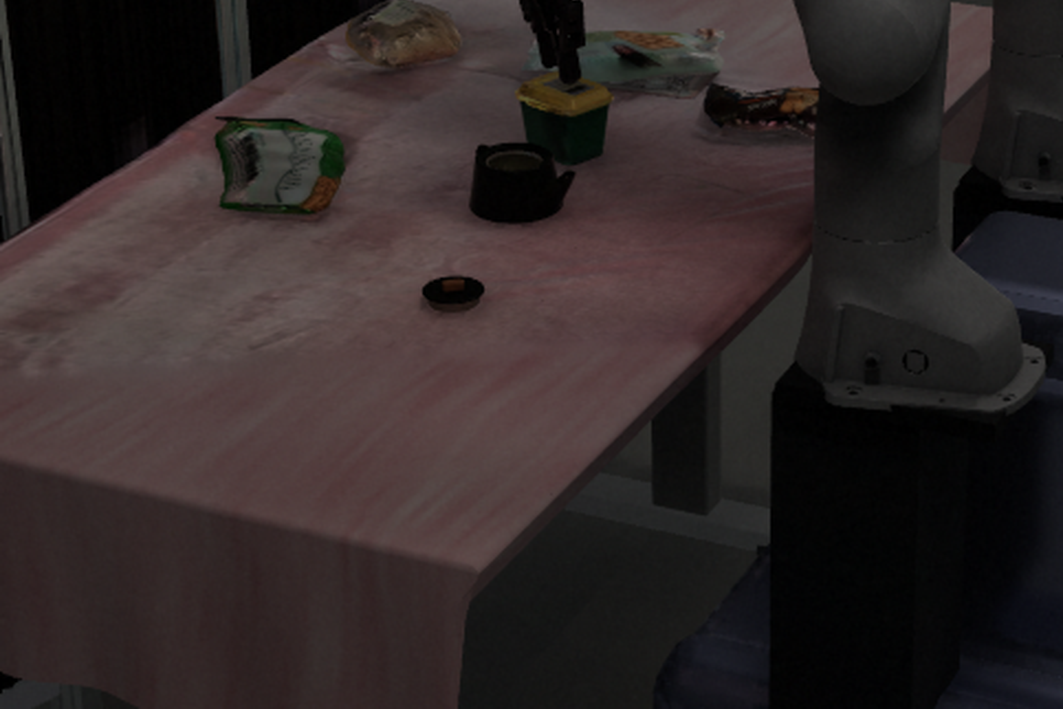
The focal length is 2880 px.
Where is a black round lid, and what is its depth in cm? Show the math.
Position in the image: (456, 291)
Endpoints: (422, 293), (483, 293)
Size in the image = 483 - 422 = 61 px
Physical size ≈ 5.8 cm
Distance = focal length × physical size / size in the image = 2880 × 5.8 / 61 = 273.8 cm
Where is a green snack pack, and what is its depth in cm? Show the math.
Position in the image: (291, 181)
Endpoints: (222, 164), (345, 169)
Size in the image = √((345 - 222)² + (169 - 164)²) = 123 px
Physical size ≈ 13.2 cm
Distance = focal length × physical size / size in the image = 2880 × 13.2 / 123 = 309.1 cm
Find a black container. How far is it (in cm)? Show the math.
Position in the image: (518, 197)
Endpoints: (470, 183), (571, 183)
Size in the image = 571 - 470 = 101 px
Physical size ≈ 10.3 cm
Distance = focal length × physical size / size in the image = 2880 × 10.3 / 101 = 293.7 cm
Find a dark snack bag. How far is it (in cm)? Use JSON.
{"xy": [795, 106], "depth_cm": 307.1}
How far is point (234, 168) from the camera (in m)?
2.991
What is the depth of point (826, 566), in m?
2.608
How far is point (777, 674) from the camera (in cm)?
267.7
